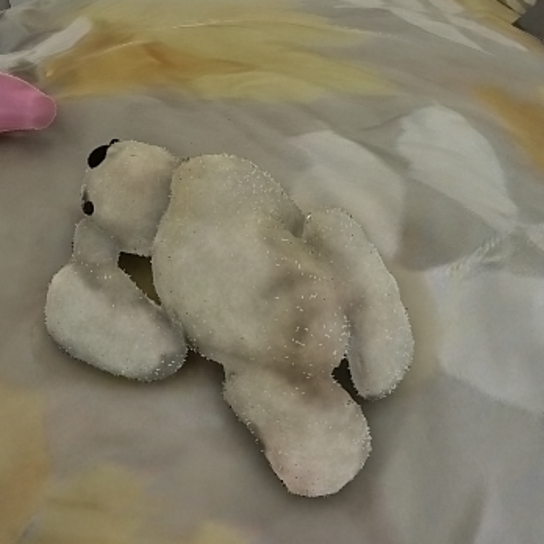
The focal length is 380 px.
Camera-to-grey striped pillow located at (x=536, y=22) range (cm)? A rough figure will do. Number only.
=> 63
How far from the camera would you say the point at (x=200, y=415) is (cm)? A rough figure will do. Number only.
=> 16
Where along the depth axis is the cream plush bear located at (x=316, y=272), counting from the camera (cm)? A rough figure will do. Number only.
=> 14
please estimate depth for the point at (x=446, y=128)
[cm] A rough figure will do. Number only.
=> 30
